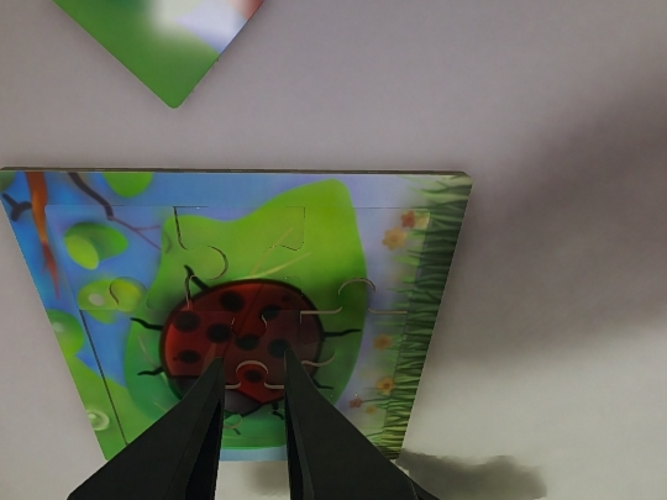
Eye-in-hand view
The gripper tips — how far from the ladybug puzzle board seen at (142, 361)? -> About 2.1 in.
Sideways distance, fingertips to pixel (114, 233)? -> 1.8 in left.
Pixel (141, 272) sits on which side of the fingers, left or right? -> Left.
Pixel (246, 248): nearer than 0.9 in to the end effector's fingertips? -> No.
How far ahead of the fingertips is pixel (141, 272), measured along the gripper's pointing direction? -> About 0.6 in.
